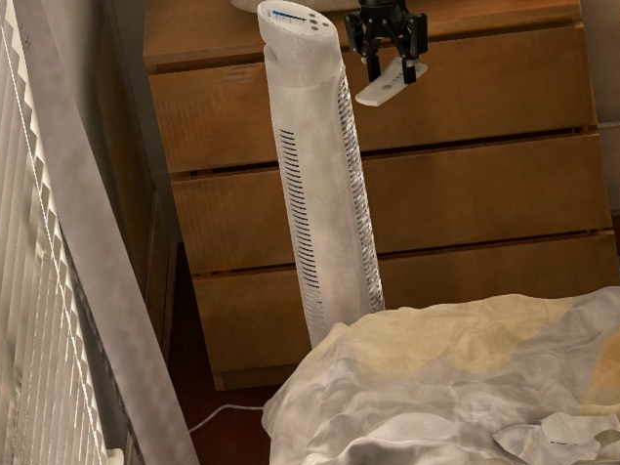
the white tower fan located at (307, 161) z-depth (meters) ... 5.0
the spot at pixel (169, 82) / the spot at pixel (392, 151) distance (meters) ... 0.6
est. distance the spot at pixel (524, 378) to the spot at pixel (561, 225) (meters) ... 1.0
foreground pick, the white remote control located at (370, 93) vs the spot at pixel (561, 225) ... white remote control located at (370, 93)
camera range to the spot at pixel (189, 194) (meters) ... 5.5
